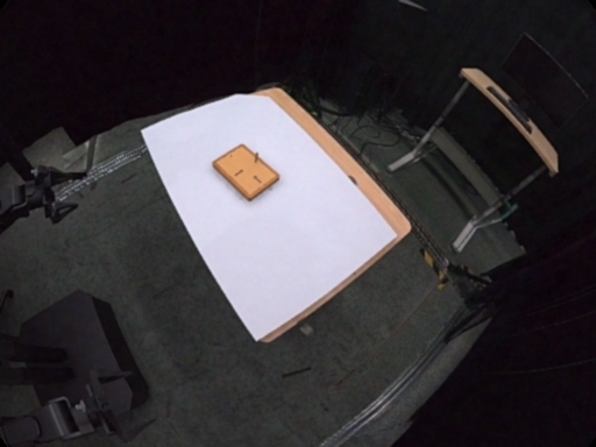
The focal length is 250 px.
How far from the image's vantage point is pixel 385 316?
1358mm

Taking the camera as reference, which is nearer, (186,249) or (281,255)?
(281,255)

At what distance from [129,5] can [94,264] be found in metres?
1.581

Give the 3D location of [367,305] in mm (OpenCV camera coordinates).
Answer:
(400, 473, 1368)

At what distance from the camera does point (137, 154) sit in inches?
57.93

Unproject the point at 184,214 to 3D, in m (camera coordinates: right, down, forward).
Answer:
(-0.302, -0.023, 0.626)

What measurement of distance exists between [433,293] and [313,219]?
1268 millimetres

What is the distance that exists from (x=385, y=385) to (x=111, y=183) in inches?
84.12

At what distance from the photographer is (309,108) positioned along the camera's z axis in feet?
6.586

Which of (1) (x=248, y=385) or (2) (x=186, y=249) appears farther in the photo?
(2) (x=186, y=249)

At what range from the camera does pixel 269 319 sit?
55.3 centimetres

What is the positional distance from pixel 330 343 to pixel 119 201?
5.015 feet

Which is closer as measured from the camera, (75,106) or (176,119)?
(176,119)

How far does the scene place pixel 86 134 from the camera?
1.427 m

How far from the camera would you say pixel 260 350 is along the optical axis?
45.16 inches

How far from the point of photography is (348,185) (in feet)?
2.565

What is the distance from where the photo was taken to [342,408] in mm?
1071

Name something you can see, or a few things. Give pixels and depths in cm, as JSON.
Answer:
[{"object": "white board", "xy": [269, 263], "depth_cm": 61.5}]
